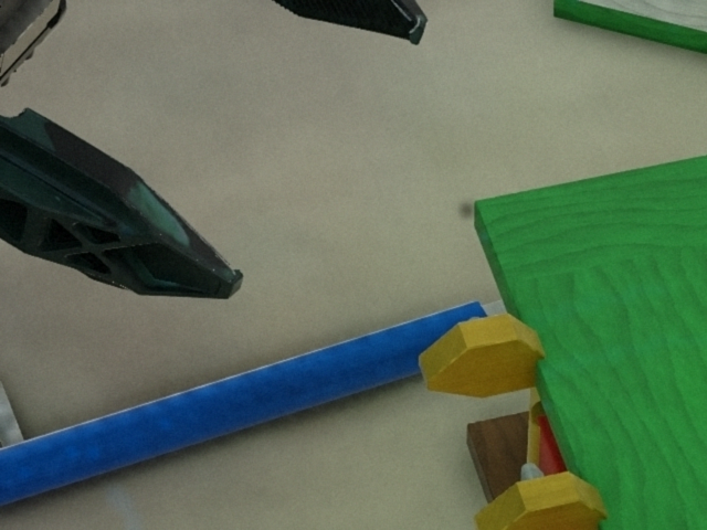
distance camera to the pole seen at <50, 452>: 55.2 cm
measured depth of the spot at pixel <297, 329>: 59.2 cm
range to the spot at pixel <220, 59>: 65.6 cm
